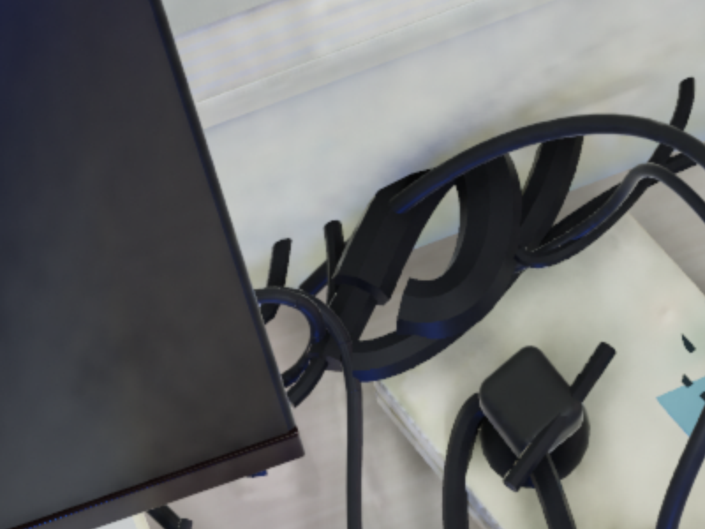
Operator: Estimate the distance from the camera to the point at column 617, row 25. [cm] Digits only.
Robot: 86.6
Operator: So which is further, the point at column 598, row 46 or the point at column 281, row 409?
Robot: point at column 598, row 46
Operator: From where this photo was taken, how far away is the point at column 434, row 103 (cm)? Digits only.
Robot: 86.8
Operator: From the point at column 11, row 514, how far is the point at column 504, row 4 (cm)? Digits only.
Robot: 20.8
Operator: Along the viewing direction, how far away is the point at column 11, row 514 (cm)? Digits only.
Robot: 74.4
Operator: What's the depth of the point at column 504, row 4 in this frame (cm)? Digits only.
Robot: 82.6
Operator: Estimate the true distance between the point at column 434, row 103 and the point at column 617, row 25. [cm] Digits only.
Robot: 6.0
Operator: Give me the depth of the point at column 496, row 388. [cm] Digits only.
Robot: 86.7
